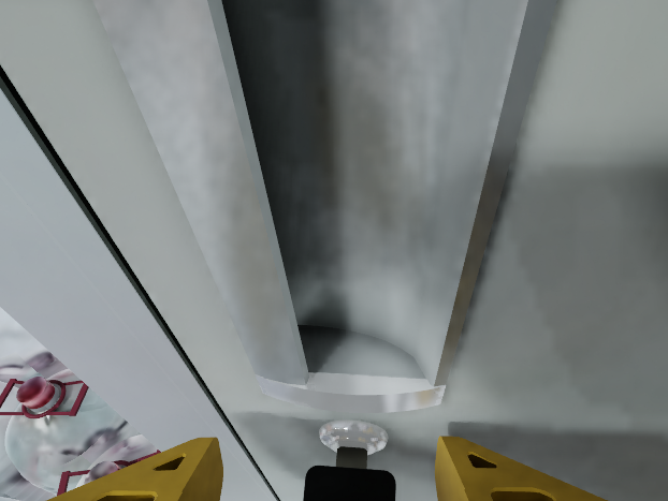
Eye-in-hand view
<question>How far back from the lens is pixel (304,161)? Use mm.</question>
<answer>roughly 64 mm</answer>
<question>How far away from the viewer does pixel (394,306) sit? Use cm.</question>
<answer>roughly 8.3 cm</answer>
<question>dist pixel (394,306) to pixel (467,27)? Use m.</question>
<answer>roughly 0.053 m</answer>
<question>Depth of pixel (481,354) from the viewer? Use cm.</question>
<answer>roughly 7.7 cm</answer>
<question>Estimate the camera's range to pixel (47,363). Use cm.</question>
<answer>roughly 105.2 cm</answer>
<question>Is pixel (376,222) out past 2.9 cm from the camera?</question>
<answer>yes</answer>
